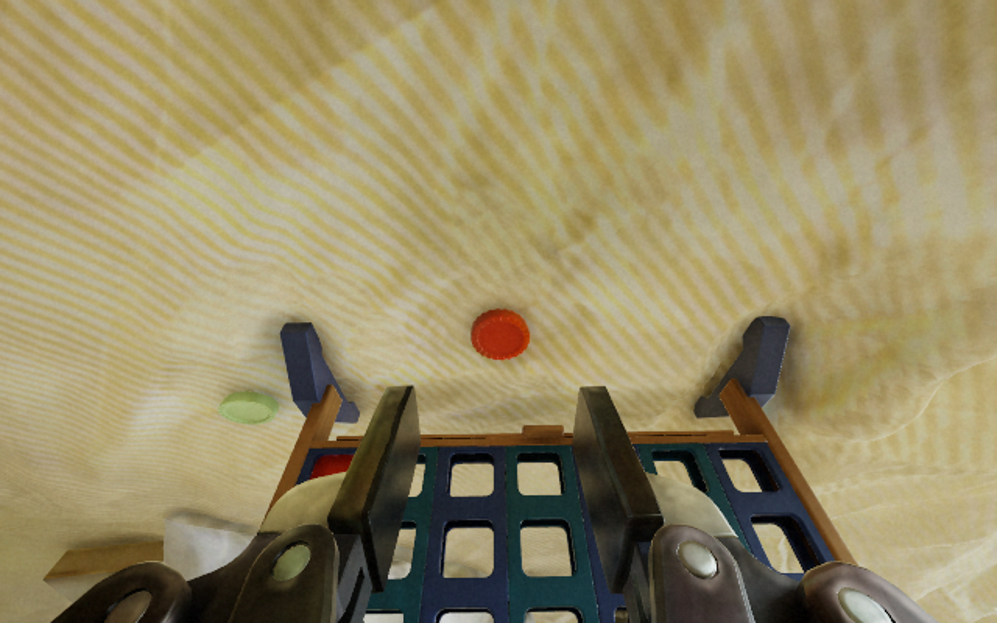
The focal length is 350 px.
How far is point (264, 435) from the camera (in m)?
0.258
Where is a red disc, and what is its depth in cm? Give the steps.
Pixel: (493, 330)
Endpoints: (470, 334), (529, 334)
Size in the image = 529 - 470 = 59 px
True size ≈ 3.1 cm
Distance = focal length * true size / size in the image = 350 * 3.1 / 59 = 18.4 cm
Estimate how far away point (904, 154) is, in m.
0.101
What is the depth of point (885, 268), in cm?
13.2
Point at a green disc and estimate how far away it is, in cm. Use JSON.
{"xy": [243, 401], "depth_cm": 21.4}
